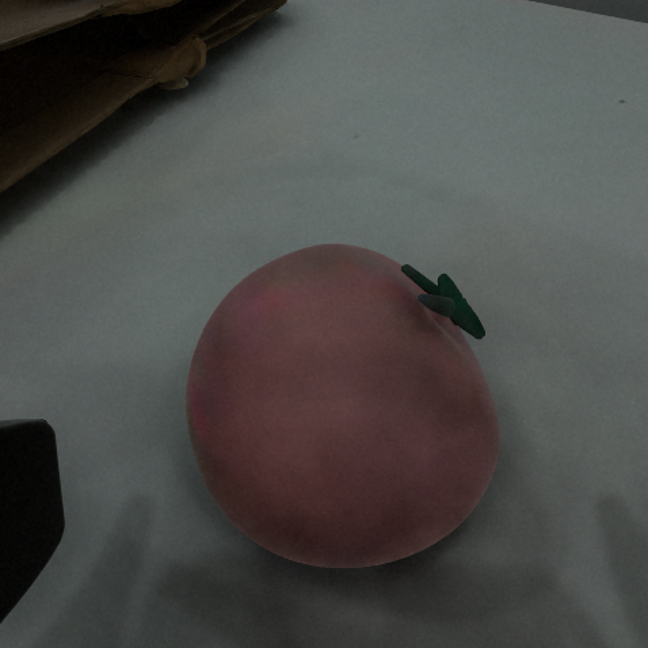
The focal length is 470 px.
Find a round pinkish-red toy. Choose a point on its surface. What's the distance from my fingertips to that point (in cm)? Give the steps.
Where the fingertips would meet: at (368, 472), depth ≈ 7.7 cm
Round pinkish-red toy: at (399, 408), depth ≈ 6.9 cm
Forward = object depth - fingertip depth = 6.9 - 7.7 = -0.8 cm
Right of the fingertips ≈ 0.4 cm
Down from the fingertips ≈ -1.2 cm
Total distance = sqrt(forward^2 + right^2 + down^2) = sqrt((-0.8)^2 + 0.4^2 + (-1.2)^2) = 1.5 cm
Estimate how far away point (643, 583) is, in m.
0.099
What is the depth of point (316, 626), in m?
0.094
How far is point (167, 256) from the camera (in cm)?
16.0
